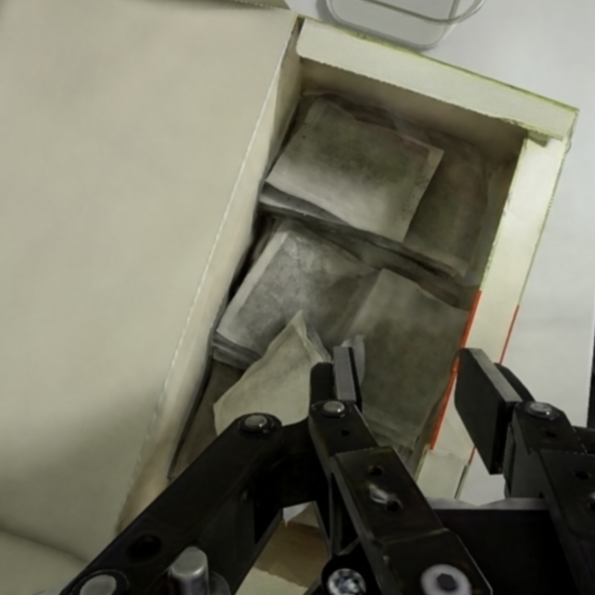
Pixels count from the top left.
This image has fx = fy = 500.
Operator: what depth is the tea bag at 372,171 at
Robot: Approx. 0.262 metres.
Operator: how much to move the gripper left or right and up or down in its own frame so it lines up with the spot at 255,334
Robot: Left 0.060 metres / down 0.024 metres.
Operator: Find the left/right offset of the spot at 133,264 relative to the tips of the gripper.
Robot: Left 0.106 metres.
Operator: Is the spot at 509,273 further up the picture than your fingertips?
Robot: Yes.
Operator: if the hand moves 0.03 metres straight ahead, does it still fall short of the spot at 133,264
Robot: Yes.
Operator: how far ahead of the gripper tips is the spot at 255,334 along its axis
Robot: Approx. 0.095 metres.
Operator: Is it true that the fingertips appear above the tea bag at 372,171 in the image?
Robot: No.
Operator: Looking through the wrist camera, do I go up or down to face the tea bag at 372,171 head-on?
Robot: Up.
